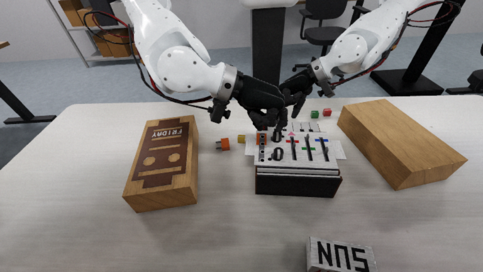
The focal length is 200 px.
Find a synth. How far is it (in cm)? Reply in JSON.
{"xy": [304, 181], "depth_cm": 45.2}
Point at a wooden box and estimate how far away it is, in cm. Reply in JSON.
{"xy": [416, 149], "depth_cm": 48.8}
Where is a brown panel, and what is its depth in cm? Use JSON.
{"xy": [152, 179], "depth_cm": 45.8}
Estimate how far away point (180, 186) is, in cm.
44.3
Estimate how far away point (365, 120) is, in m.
0.575
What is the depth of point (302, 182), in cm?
45.4
